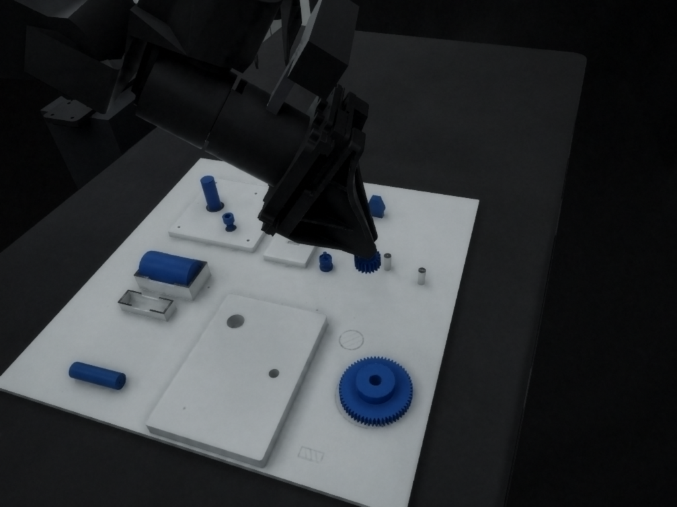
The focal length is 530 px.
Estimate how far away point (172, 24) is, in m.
0.309
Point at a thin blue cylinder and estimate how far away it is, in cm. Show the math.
Pixel: (118, 383)
Edges: (69, 368), (124, 382)
Apparent size = √((124 - 69)² + (382 - 368)²) = 57 px
True size ≈ 5.1 cm
Depth = focal length × true size / apparent size = 530 × 5.1 / 57 = 47.4 cm
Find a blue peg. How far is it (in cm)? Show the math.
Pixel: (211, 200)
Edges: (206, 175), (215, 210)
Apparent size = √((215 - 206)² + (210 - 175)²) = 36 px
True size ≈ 4.4 cm
Depth = focal length × true size / apparent size = 530 × 4.4 / 36 = 64.8 cm
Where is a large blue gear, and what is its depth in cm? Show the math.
Pixel: (379, 389)
Edges: (339, 391), (412, 391)
Apparent size = 412 - 339 = 73 px
True size ≈ 6.1 cm
Depth = focal length × true size / apparent size = 530 × 6.1 / 73 = 44.3 cm
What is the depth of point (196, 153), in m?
0.765
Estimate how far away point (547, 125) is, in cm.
76.8
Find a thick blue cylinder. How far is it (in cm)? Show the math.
Pixel: (164, 267)
Edges: (139, 262), (195, 274)
Apparent size = √((195 - 139)² + (274 - 262)²) = 57 px
True size ≈ 6.0 cm
Depth = focal length × true size / apparent size = 530 × 6.0 / 57 = 55.8 cm
